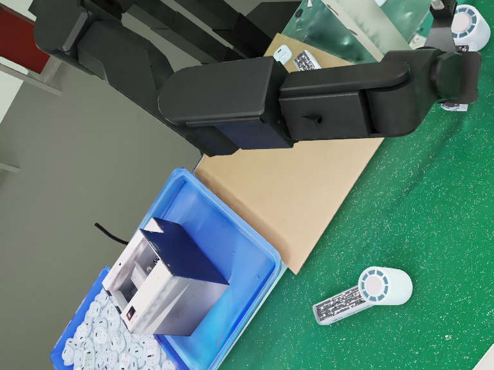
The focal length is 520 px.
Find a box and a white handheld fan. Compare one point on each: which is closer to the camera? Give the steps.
Box: pixel (145, 307), depth ~ 82.9 cm
White handheld fan: pixel (380, 291), depth ~ 71.0 cm
Depths: 71.0 < 82.9
Answer: white handheld fan
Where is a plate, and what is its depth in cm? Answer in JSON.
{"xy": [150, 350], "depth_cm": 95.3}
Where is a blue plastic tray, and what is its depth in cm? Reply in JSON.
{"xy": [231, 257], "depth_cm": 93.2}
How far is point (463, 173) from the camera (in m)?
0.75
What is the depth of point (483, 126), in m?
0.75
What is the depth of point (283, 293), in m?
0.88
